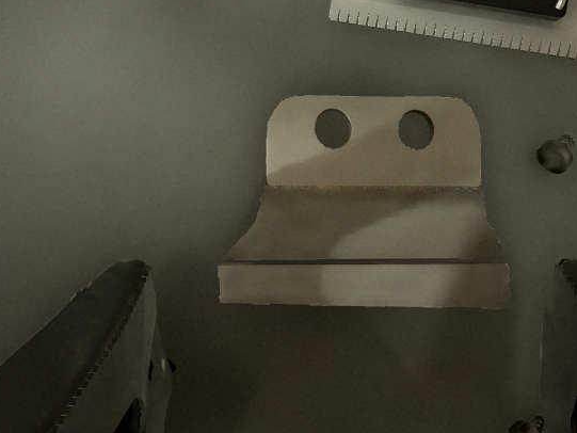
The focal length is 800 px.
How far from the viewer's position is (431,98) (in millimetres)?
99

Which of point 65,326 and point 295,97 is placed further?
point 295,97

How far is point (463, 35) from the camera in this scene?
0.101m

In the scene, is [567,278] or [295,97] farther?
[295,97]

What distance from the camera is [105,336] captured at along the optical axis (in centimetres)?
6.7

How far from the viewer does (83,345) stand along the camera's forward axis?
0.213 feet

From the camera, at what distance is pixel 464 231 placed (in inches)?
3.91

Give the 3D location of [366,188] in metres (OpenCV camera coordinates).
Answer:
(0.010, -0.004, 0.099)

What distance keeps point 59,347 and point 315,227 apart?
0.139 ft

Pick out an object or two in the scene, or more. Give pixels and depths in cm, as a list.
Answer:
- tiny dark screw (557, 163): 9.8 cm
- small flat metal plate (439, 202): 9.9 cm

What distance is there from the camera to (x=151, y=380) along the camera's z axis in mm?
82

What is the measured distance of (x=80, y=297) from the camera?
7.4 centimetres

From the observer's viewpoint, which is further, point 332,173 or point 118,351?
point 332,173

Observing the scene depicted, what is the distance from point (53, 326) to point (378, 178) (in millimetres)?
46

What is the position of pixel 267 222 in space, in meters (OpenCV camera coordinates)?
(-0.003, 0.001, 0.099)

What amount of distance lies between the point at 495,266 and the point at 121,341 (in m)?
0.051

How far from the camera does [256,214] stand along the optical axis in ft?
0.327
